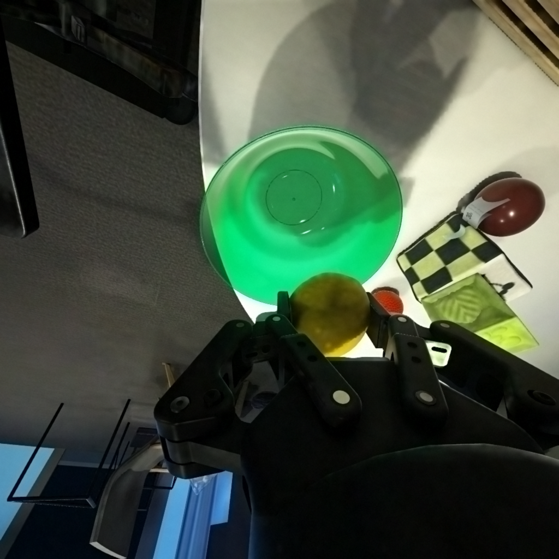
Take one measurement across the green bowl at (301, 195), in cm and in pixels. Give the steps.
Real size ≈ 14.9 cm
Edges: (200, 236), (400, 187)
Apparent size = √((400 − 200)² + (236 − 187)²) = 206 px
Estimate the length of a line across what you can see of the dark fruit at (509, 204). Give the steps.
Real size ≈ 5.2 cm
Edges: (506, 178), (514, 234)
Apparent size = √((514 − 506)² + (234 − 178)²) = 57 px
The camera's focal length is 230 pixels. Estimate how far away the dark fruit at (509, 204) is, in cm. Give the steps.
Depth = focal length × real size ÷ apparent size = 230 × 5.2 ÷ 57 = 21.0 cm
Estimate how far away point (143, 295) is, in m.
1.37
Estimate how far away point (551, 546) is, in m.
0.03
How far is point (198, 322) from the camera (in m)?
1.54
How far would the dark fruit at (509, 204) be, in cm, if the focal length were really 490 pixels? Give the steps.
Depth = focal length × real size ÷ apparent size = 490 × 5.2 ÷ 57 = 44.7 cm
